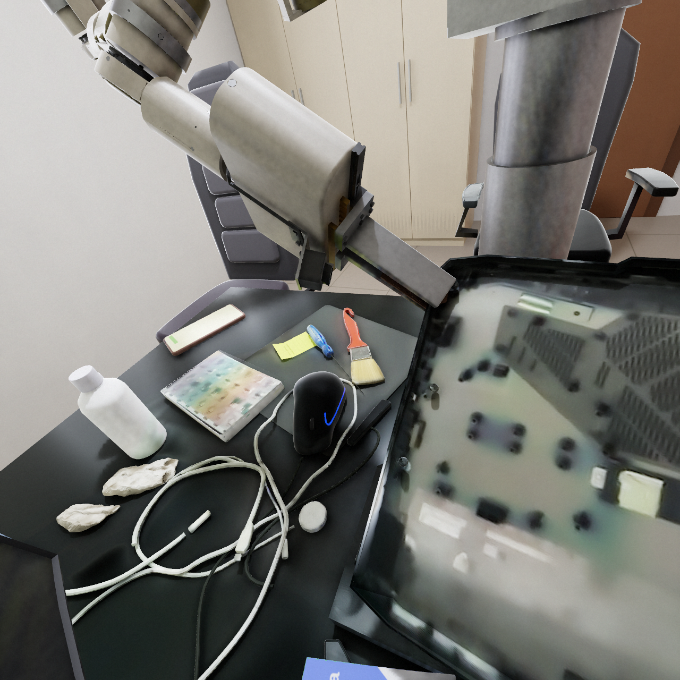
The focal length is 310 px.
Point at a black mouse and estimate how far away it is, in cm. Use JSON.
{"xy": [329, 401], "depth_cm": 38.5}
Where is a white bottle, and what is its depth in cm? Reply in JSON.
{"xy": [106, 396], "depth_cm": 36.1}
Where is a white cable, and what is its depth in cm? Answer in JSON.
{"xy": [265, 585], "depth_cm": 27.4}
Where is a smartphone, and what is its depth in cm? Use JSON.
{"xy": [190, 333], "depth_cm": 63.2}
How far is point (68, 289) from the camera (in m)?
1.570
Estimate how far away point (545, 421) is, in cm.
19.5
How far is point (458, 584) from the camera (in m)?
0.192
